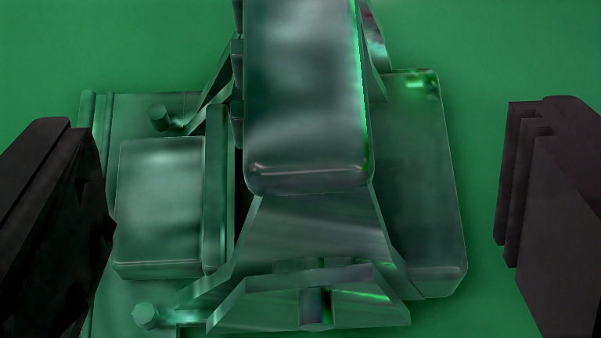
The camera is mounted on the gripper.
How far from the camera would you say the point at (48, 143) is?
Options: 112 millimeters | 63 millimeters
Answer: 63 millimeters
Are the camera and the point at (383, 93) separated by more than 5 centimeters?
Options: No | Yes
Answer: Yes
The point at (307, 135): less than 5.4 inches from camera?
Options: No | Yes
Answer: Yes
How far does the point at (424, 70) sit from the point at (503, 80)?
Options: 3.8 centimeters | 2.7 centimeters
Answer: 2.7 centimeters
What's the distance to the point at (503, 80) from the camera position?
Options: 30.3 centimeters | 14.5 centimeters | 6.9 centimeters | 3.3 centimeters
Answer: 14.5 centimeters
